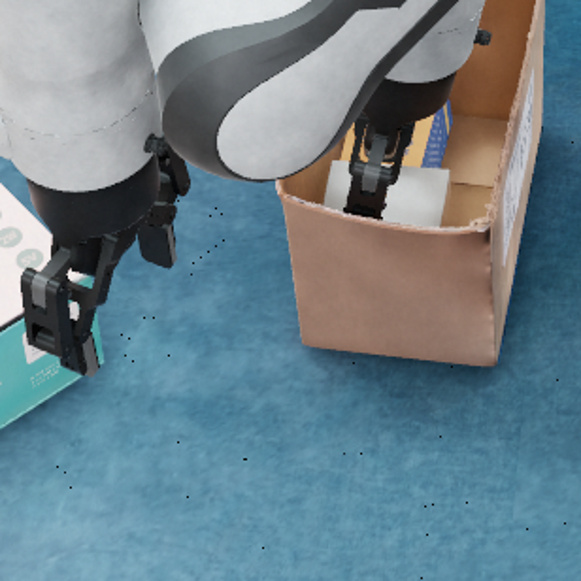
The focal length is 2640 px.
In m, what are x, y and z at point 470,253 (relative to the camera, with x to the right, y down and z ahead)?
(0.118, -0.024, 1.734)

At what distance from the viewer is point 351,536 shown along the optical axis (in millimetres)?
1759

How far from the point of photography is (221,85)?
1302 mm

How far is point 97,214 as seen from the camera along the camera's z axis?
146.8 centimetres

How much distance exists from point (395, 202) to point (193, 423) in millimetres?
207

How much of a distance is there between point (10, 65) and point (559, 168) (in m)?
0.670

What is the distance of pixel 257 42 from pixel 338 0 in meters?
0.045

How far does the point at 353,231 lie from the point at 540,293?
200 millimetres

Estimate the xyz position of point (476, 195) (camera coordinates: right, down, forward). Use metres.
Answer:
(0.136, -0.070, 1.936)

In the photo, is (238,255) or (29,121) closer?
(29,121)

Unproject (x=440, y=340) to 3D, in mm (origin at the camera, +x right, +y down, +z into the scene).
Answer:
(103, 34, 1822)

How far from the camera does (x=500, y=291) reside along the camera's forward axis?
1810 mm

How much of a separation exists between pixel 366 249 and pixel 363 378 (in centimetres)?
12.6

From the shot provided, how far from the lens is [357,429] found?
181.5 centimetres

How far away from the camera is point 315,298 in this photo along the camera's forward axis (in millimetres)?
1816

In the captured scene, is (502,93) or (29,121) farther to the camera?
(502,93)

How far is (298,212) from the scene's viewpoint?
174.5 cm

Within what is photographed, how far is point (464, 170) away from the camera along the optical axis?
194.7cm

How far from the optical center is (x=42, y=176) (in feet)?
4.727

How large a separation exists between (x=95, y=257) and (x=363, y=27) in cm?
28.1
